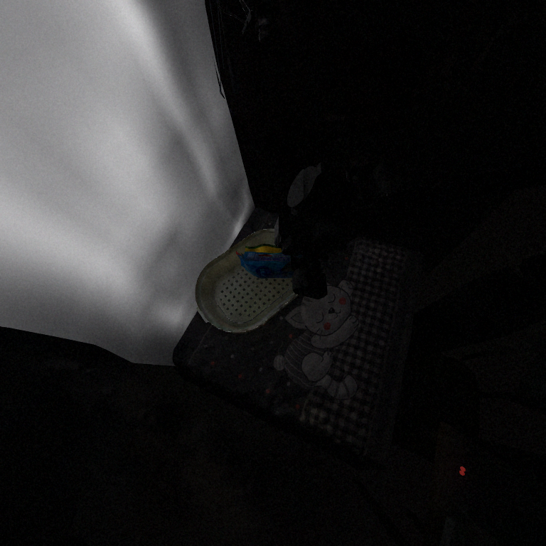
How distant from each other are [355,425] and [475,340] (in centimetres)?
42.8

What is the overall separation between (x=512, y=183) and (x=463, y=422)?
1.087 m

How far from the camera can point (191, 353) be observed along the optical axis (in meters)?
0.531

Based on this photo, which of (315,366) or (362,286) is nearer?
(315,366)

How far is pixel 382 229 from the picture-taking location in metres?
0.329

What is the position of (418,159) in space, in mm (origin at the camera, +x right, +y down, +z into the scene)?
(173, -135, 265)

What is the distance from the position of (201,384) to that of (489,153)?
2.208ft

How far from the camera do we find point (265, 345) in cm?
52.7

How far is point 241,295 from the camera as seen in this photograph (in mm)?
583

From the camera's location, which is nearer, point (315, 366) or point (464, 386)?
point (315, 366)

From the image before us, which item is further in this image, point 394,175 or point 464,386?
point 464,386

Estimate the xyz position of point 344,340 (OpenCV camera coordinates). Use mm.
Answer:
(167, 159, 522)

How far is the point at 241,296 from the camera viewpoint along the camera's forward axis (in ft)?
1.908

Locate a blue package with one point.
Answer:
[269,266]

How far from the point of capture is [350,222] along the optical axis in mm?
312

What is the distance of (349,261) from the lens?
0.616 meters

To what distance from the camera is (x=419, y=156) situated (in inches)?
10.52

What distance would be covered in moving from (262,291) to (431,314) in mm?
562
